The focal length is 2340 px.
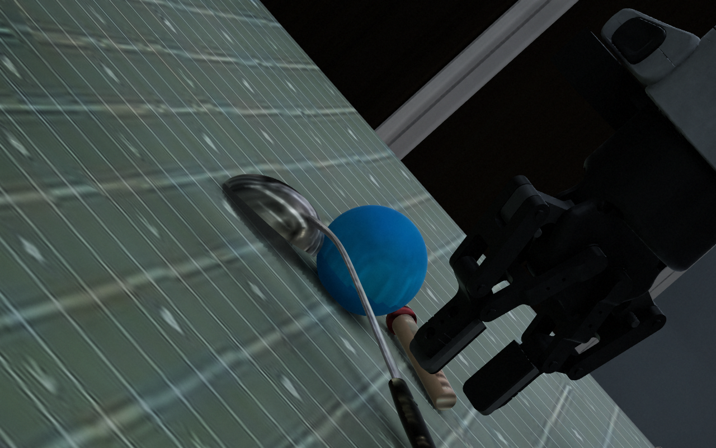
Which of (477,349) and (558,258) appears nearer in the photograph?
(558,258)

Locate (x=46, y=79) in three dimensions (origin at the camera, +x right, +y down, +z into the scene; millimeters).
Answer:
(-151, -70, 1134)

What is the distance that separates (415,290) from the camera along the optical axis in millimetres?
1331

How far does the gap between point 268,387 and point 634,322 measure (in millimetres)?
242

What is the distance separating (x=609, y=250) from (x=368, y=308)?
0.15 m

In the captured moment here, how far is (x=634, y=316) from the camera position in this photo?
1.21 metres

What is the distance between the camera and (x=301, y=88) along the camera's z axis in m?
1.89

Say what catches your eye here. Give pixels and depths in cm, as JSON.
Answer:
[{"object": "ladle", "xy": [282, 199], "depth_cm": 128.5}]

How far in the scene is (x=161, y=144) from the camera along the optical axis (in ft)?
4.10

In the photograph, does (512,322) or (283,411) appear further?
(512,322)

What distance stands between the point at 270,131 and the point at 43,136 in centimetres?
55.6

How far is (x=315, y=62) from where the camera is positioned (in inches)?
98.85

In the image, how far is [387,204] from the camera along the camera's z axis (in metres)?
1.81

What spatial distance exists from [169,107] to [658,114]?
328mm

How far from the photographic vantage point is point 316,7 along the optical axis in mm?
2456

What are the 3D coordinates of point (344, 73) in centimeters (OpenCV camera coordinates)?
(-1.5, -16.4, 254.5)

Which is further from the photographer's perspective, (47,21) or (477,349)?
(477,349)

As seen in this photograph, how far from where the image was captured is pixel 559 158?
109.41 inches
